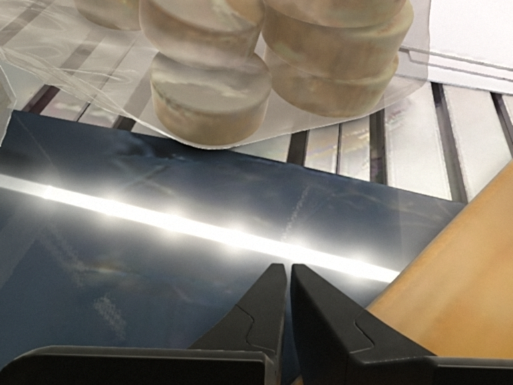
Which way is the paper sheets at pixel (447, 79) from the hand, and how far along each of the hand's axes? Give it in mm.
The move is 109 mm to the right, 67 mm up and 131 mm forward.
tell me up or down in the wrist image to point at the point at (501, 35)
The gripper should go up.
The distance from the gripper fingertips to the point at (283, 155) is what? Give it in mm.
Estimated at 67 mm.
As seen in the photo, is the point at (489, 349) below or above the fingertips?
The point at (489, 349) appears below the fingertips in the photo.
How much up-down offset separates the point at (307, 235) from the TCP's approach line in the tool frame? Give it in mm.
Go 4 mm up.
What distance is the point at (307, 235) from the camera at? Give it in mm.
The camera is 134 mm from the point at (307, 235).
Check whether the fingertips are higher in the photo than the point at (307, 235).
No.
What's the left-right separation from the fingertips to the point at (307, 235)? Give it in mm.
I'd say 10 mm to the right.
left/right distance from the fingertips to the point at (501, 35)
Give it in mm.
For the point at (501, 35): 169 mm to the right.
